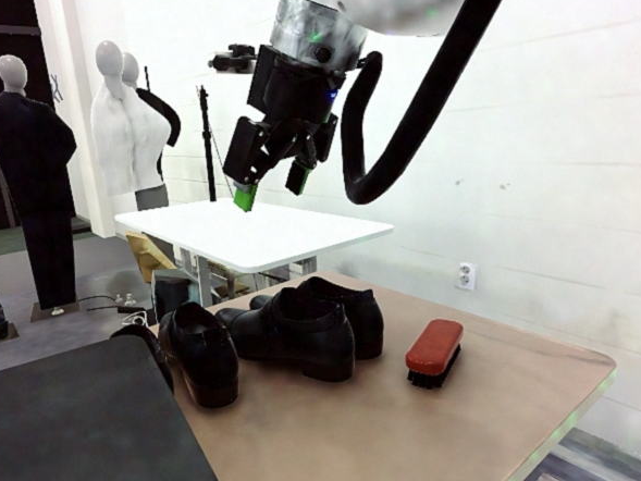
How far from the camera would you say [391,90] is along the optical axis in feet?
6.677

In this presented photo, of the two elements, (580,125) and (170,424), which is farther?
(580,125)

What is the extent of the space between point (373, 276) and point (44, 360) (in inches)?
78.63

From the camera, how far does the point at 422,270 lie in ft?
6.956

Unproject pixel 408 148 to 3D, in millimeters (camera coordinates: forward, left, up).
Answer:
(294, -56, 59)

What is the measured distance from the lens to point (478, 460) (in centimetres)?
46.4

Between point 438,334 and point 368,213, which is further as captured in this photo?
point 368,213

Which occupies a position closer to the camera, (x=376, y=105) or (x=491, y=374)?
(x=491, y=374)

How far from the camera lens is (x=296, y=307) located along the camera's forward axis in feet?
2.264

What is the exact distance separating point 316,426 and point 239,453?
0.307 ft

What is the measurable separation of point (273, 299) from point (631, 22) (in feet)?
4.643

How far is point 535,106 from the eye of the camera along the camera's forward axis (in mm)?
1624

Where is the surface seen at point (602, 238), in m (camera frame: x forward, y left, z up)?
(1.566, -0.927, 0.005)

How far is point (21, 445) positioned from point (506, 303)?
5.918 ft

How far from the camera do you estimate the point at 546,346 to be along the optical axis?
0.684m

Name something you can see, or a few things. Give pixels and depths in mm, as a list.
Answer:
- shoe brush (426, 353): 594 mm

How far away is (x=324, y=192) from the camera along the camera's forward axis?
8.160 feet

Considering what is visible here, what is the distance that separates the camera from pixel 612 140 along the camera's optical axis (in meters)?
1.488
